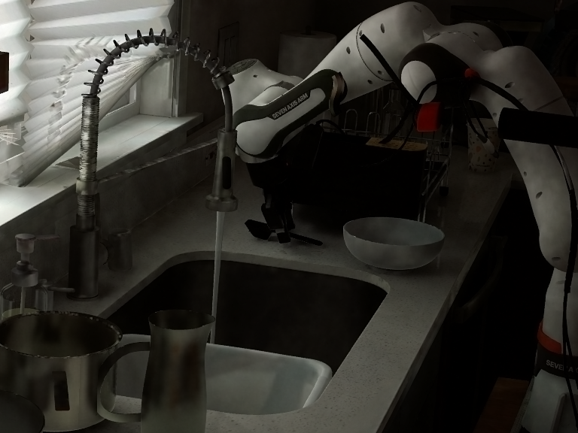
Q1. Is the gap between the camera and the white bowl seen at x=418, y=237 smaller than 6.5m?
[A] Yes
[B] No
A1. A

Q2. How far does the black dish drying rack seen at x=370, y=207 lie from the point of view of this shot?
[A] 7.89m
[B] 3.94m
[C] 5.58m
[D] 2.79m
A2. D

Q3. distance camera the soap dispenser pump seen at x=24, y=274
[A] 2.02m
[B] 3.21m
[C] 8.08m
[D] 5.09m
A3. A

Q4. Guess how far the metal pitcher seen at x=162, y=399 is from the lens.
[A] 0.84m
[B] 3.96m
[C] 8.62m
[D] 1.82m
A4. D

